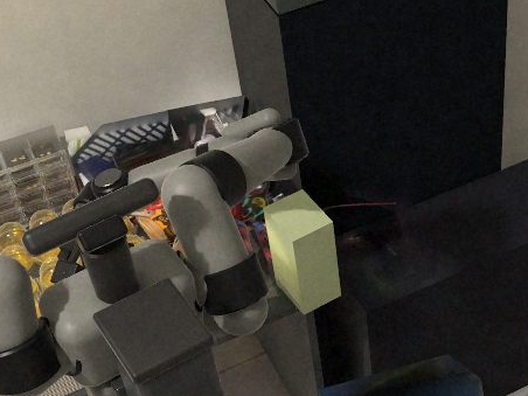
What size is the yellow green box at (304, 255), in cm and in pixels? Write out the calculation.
Real span ~ 23.0 cm
Endpoints: (293, 193), (314, 309)
Span in the image = sqrt((314 - 293)**2 + (309 - 193)**2) = 118 px
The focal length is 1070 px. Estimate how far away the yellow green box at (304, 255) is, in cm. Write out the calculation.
Depth = focal length * real span / span in the image = 1070 * 23.0 / 118 = 208.6 cm
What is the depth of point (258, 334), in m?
2.85
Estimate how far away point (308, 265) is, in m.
1.97
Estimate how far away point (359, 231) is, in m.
2.41
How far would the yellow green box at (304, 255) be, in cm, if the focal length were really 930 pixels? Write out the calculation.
Depth = focal length * real span / span in the image = 930 * 23.0 / 118 = 181.3 cm
